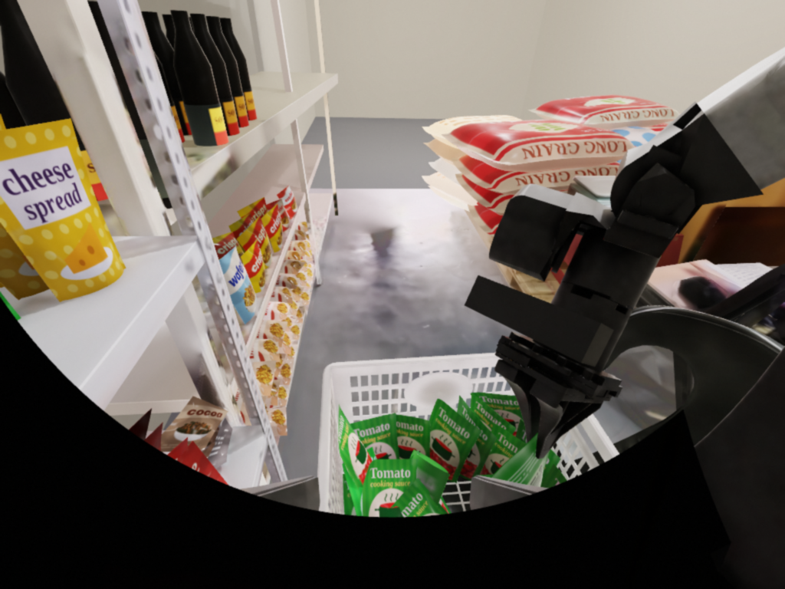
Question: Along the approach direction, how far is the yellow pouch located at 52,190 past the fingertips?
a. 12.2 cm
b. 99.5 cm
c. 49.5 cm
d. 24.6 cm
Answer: d.

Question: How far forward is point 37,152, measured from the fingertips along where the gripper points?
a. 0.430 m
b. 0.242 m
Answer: b.

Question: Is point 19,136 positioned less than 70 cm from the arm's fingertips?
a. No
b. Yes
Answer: b.

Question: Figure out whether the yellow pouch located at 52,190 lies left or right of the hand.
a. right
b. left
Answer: b.

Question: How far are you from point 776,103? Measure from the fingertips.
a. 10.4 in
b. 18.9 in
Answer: a.

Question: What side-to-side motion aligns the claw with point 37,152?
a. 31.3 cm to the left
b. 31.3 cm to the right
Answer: a.

